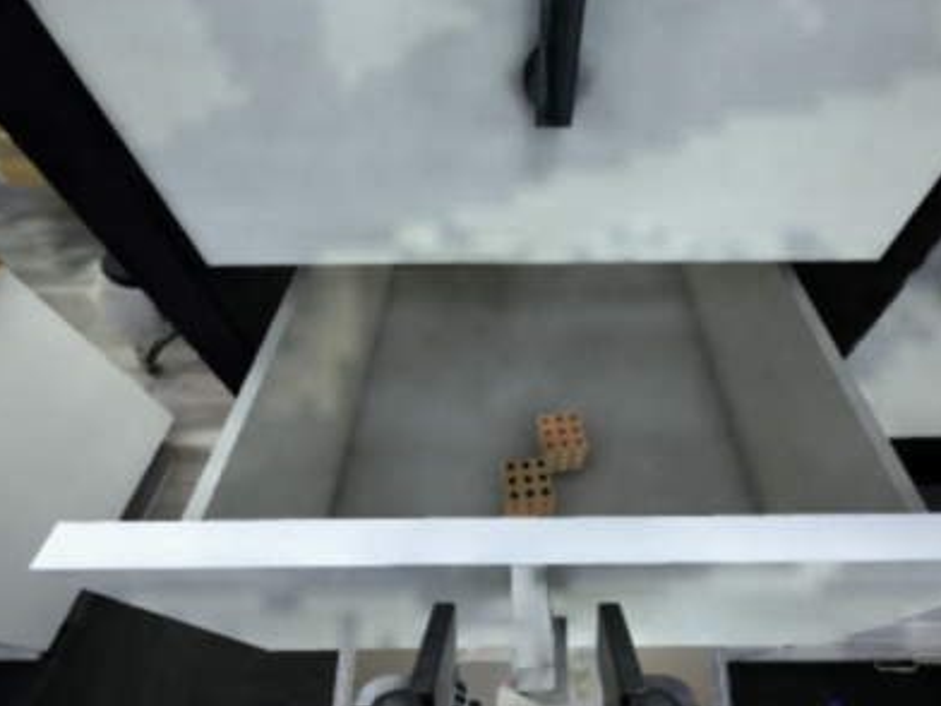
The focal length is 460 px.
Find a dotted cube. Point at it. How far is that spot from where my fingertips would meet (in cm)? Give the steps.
Where the fingertips would meet: at (527, 626), depth ~ 15.1 cm
Dotted cube: at (562, 440), depth ~ 29.8 cm
Ahead = object depth - fingertip depth = 29.8 - 15.1 = 14.7 cm
Right of the fingertips ~ 2.3 cm
Down from the fingertips ~ -4.4 cm
Total distance = sqrt(ahead**2 + right**2 + down**2) = sqrt(14.7**2 + 2.3**2 + (-4.4)**2) = 15.5 cm
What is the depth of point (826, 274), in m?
0.27
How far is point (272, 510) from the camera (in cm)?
23.7
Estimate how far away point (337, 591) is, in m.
0.17
